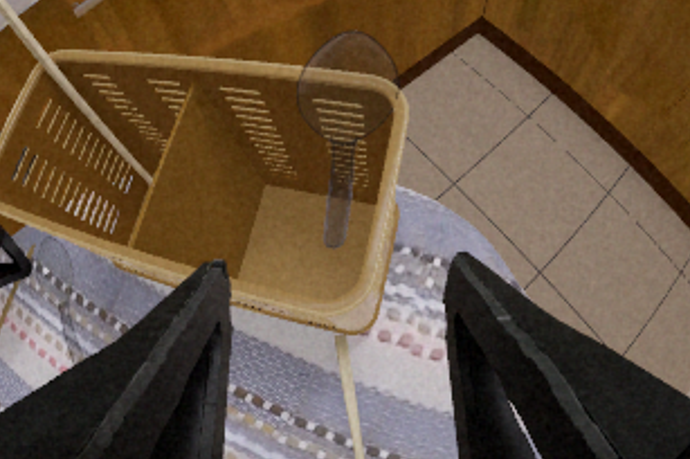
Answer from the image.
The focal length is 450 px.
<question>How far ahead of the fingertips, along the approach axis, is the chopstick at pixel (30, 43)? Use inches.</question>
<answer>5.0</answer>
<question>I need the approach-axis distance from the fingertips to the surface at (239, 241). Use inches.</question>
<answer>5.7</answer>
<question>The distance from the gripper fingertips to the surface at (394, 129) is what? Use inches.</question>
<answer>3.0</answer>
<question>Could you tell me how far to the left or right the chopstick at pixel (30, 43) is from the fingers? Use inches. Positive means right.</question>
<answer>-6.1</answer>
<question>left or right for the surface at (239, 241)</question>
<answer>left</answer>
<question>Along the approach direction, how far must the gripper still advance to reach the surface at (297, 282)? Use inches.</question>
<answer>5.2</answer>
<question>is the surface at (297, 282) more right than the gripper fingers</question>
<answer>no</answer>
